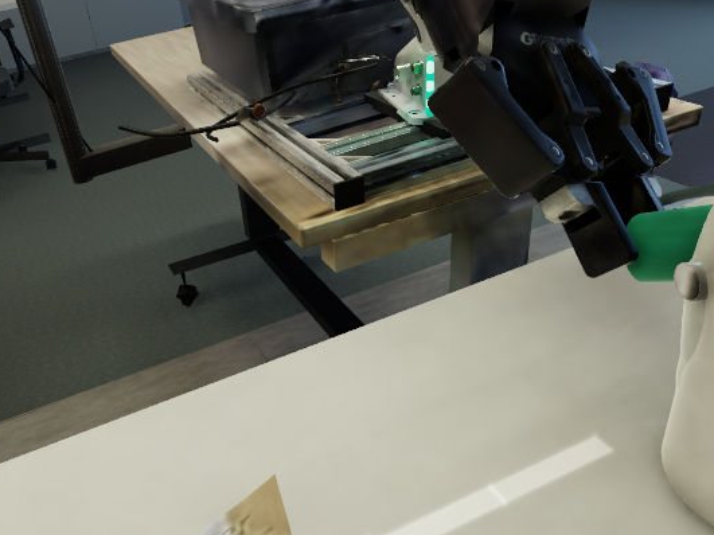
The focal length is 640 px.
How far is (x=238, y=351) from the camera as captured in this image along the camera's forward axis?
1.740 metres

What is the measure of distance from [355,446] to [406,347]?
0.080 m

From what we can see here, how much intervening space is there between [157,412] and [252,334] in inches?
58.93

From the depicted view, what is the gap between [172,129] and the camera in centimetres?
112.3

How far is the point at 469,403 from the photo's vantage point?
331 millimetres

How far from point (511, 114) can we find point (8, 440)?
1.581 meters

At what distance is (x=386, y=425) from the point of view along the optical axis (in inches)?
12.55

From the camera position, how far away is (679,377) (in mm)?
278

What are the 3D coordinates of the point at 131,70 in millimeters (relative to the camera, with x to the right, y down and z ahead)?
(-539, -466, 1460)

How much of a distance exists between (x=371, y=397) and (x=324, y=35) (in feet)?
2.488

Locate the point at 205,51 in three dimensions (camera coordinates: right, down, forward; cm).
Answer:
(-29.4, -40.8, 119.5)

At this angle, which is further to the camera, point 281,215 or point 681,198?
point 281,215

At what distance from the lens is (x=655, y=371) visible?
0.349 meters

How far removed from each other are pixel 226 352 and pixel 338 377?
1.443 m

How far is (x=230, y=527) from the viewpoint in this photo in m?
0.179

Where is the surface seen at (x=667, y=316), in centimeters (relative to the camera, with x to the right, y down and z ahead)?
(16.5, 2.8, 38.8)

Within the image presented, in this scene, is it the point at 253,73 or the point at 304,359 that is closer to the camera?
the point at 304,359

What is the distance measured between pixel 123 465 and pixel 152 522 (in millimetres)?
40

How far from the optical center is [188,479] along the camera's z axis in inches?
11.41

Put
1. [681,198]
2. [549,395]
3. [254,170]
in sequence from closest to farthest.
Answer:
[549,395]
[681,198]
[254,170]

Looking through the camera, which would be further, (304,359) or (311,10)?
(311,10)

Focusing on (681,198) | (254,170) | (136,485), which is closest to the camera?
(136,485)

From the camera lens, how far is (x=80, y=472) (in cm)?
29.3
